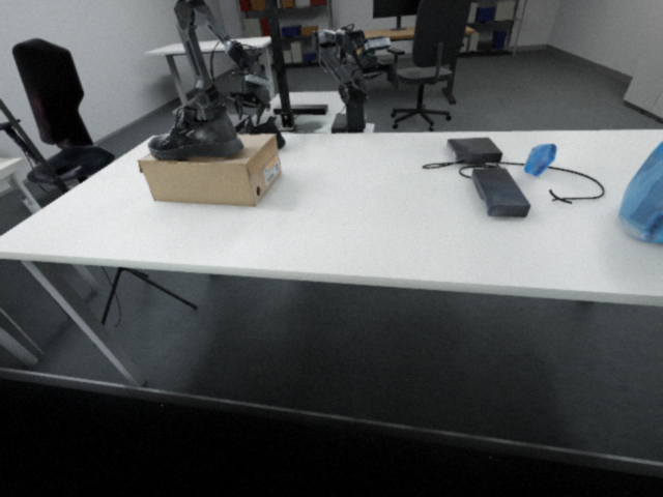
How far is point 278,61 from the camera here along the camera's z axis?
1242mm

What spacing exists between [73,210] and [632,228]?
4.590 feet

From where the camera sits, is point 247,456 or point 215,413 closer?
point 247,456

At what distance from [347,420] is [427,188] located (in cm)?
78.9

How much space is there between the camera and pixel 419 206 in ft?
2.71

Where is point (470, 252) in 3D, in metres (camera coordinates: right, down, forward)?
(0.290, 0.008, 0.676)

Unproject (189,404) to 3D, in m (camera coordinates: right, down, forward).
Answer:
(-0.536, 0.587, 1.223)

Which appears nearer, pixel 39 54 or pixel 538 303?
pixel 538 303

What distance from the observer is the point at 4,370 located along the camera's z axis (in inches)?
52.35

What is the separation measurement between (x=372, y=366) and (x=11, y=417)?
55.56 inches

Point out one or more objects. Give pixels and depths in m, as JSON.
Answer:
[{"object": "brown cardboard shoe box", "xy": [238, 180], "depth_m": 0.833}, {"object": "small blue block", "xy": [542, 161], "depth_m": 0.852}, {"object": "black chair", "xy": [42, 67], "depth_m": 1.759}, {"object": "laptop charger", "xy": [503, 192], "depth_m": 0.788}]

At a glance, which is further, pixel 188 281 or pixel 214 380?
pixel 188 281

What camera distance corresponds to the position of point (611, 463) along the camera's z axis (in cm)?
95.6

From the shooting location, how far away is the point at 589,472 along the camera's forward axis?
984 mm

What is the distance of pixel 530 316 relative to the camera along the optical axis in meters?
1.44

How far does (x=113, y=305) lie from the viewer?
1.68 meters

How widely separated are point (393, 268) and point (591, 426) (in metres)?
1.02

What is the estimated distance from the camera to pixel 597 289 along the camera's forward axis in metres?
0.57
